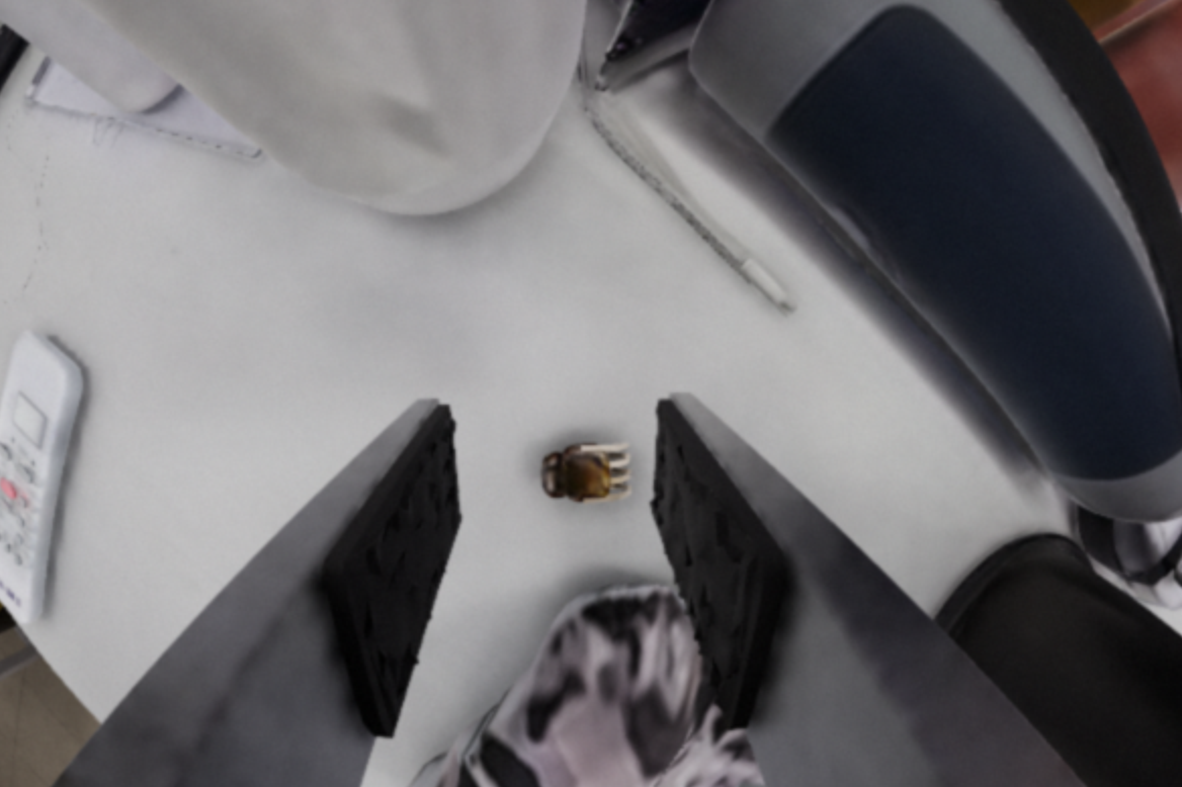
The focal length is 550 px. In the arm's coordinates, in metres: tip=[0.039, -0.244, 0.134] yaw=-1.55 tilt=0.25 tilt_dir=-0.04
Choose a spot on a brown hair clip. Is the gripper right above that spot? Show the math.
Brown hair clip: at (589, 470)
Going straight down, the gripper lands at: (553, 431)
Gap right in the picture ≈ 0.011 m
Gap up in the picture ≈ -0.011 m
Picture right, in the arm's axes = (cos(yaw), sin(yaw)) = (cos(-1.55), sin(-1.55)) = (0.021, -1.000)
Picture up, in the arm's axes = (-sin(yaw), cos(yaw)) = (1.000, 0.021)
Move = gap right × picture right + gap up × picture up = 0.011 × (0.021, -1.000) + (-0.011) × (1.000, 0.021) = (-0.011, -0.011) m
Goal = tip + move = (0.039, -0.244) + (-0.011, -0.011) = (0.028, -0.255) m
Length of the move = √((-0.011)² + (-0.011)²) = 0.016 m
Lined up (within 0.02 m)? 0.016 < 0.02, so yes
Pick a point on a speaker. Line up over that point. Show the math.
Speaker: at (883, 118)
Going straight down, the gripper lands at: (553, 431)
Gap right in the picture ≈ 0.078 m
Gap up in the picture ≈ 0.075 m
Picture right, in the arm's axes = (cos(yaw), sin(yaw)) = (cos(-1.55), sin(-1.55)) = (0.021, -1.000)
Picture up, in the arm's axes = (-sin(yaw), cos(yaw)) = (1.000, 0.021)
Move = gap right × picture right + gap up × picture up = 0.078 × (0.021, -1.000) + 0.075 × (1.000, 0.021) = (0.077, -0.076) m
Goal = tip + move = (0.039, -0.244) + (0.077, -0.076) = (0.116, -0.320) m
Length of the move = √(0.077² + (-0.076)²) = 0.108 m
Already lined up (within 0.02 m)? 0.108 ≥ 0.02, so no
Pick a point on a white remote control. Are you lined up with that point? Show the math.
White remote control: at (41, 401)
Going straight down, the gripper lands at: (553, 431)
Gap right in the picture ≈ -0.214 m
Gap up in the picture ≈ 0.016 m
Picture right, in the arm's axes = (cos(yaw), sin(yaw)) = (cos(-1.55), sin(-1.55)) = (0.021, -1.000)
Picture up, in the arm's axes = (-sin(yaw), cos(yaw)) = (1.000, 0.021)
Move = gap right × picture right + gap up × picture up = -0.214 × (0.021, -1.000) + 0.016 × (1.000, 0.021) = (0.012, 0.214) m
Goal = tip + move = (0.039, -0.244) + (0.012, 0.214) = (0.051, -0.030) m
Length of the move = √(0.012² + 0.214²) = 0.214 m
Lined up (within 0.02 m)? 0.214 ≥ 0.02, so no
